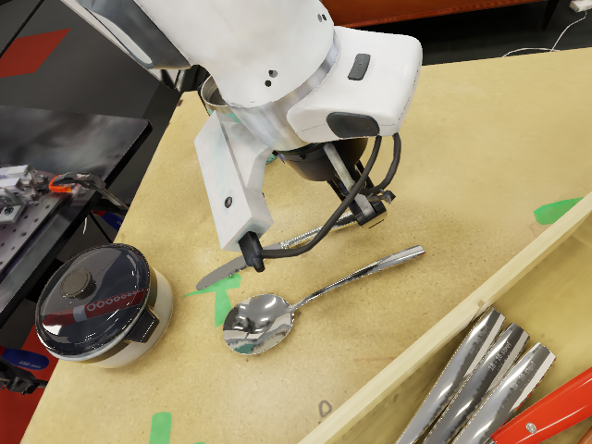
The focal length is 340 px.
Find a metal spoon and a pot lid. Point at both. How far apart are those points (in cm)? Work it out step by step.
Metal spoon: at (250, 332), depth: about 36.5 cm
Pot lid: at (110, 282), depth: about 34.5 cm
Gap in the image plane: about 15.0 cm
Depth gap = 36.5 - 34.5 = 2.0 cm
Total distance = sqrt(gap in the image plane^2 + depth gap^2) = sqrt(15.0^2 + 2.0^2) = 15.1 cm
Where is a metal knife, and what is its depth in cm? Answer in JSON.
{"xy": [221, 274], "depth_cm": 41.3}
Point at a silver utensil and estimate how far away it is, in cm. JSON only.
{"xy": [471, 401], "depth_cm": 18.0}
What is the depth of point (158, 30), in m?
0.20
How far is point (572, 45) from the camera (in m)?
1.51
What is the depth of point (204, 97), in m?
0.44
